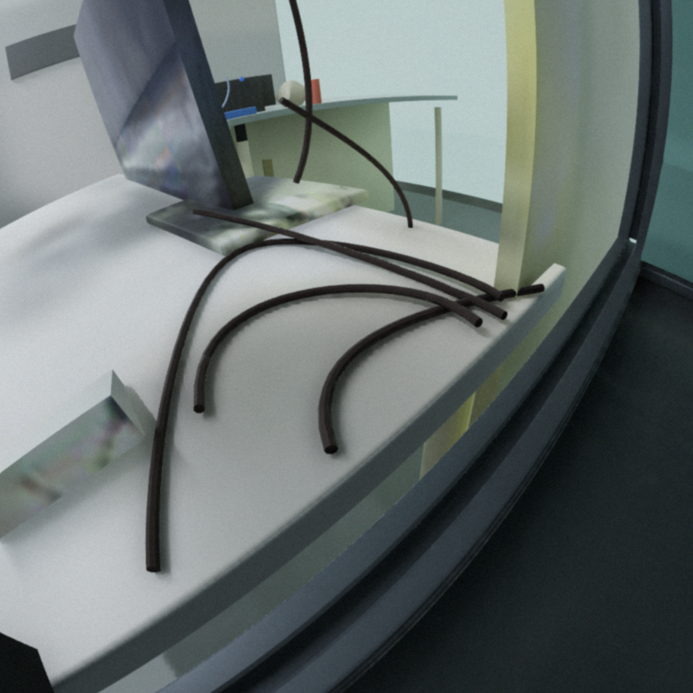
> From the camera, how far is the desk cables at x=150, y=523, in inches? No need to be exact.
4 in
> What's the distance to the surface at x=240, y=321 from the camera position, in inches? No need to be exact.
8 in
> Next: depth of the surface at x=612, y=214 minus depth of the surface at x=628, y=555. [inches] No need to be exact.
12 in
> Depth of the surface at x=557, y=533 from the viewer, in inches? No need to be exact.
3 in
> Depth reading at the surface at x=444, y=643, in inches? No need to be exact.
3 in
